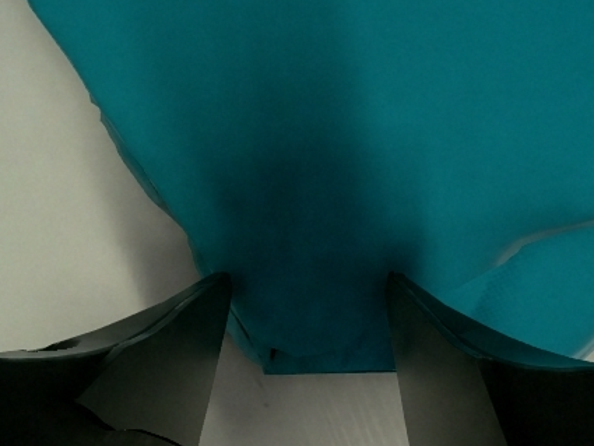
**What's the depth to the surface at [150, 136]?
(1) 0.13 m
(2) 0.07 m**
(1)

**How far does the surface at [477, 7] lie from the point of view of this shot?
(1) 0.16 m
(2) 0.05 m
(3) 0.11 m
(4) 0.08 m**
(3)

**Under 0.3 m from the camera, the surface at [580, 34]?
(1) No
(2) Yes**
(2)

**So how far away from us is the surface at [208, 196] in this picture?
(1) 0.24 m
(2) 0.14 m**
(2)

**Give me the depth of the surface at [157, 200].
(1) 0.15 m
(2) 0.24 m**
(1)

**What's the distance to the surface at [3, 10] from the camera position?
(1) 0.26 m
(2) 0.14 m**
(2)

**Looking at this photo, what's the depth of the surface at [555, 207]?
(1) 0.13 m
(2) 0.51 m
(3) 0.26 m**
(1)

